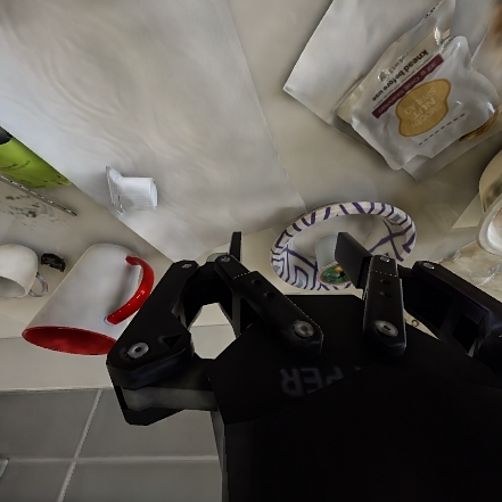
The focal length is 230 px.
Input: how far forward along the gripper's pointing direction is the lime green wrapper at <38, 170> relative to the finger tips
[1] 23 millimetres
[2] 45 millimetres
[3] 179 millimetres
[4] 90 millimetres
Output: 2
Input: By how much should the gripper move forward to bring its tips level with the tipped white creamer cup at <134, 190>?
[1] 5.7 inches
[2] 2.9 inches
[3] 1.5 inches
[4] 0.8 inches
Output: 3
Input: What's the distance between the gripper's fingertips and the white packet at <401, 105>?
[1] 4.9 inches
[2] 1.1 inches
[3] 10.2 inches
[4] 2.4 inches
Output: 1
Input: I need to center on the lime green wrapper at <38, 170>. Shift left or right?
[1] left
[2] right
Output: 1
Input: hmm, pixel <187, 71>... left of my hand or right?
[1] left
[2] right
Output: 1
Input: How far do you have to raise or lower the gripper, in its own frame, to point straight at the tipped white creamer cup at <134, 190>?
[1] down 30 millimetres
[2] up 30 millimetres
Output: 2
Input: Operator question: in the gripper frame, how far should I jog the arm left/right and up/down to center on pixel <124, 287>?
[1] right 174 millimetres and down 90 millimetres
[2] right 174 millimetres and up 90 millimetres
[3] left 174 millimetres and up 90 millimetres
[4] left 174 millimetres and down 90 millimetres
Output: 4
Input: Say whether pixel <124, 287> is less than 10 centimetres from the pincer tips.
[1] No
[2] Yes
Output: 1
